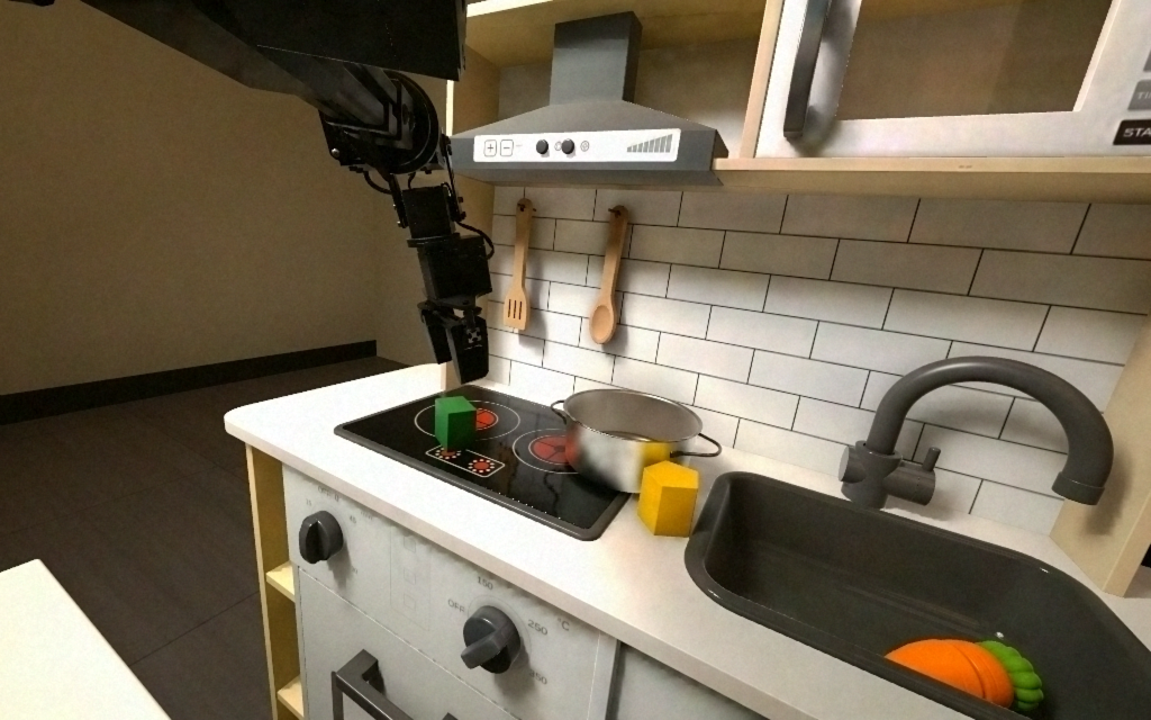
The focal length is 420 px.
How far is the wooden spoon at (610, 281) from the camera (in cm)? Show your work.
Actual size ≈ 15.0 cm
Opposite edges: (598, 344), (625, 207)
Apparent size = √((625 − 598)² + (344 − 207)²) = 140 px
Depth = focal length × actual size / apparent size = 420 × 15.0 / 140 = 45.0 cm
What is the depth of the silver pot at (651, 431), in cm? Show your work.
Actual size ≈ 12.4 cm
Opposite edges: (567, 458), (691, 409)
Apparent size = √((691 − 567)² + (458 − 409)²) = 133 px
Depth = focal length × actual size / apparent size = 420 × 12.4 / 133 = 39.2 cm
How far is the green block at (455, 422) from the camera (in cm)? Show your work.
Actual size ≈ 5.0 cm
Opposite edges: (455, 397), (455, 451)
Apparent size = 451 − 397 = 54 px
Depth = focal length × actual size / apparent size = 420 × 5.0 / 54 = 38.9 cm
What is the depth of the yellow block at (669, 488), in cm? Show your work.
Actual size ≈ 5.0 cm
Opposite edges: (662, 535), (673, 463)
Apparent size = √((673 − 662)² + (535 − 463)²) = 73 px
Depth = focal length × actual size / apparent size = 420 × 5.0 / 73 = 28.8 cm
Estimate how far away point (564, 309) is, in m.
0.515
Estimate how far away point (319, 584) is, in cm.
38.2
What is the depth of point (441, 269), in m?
0.312
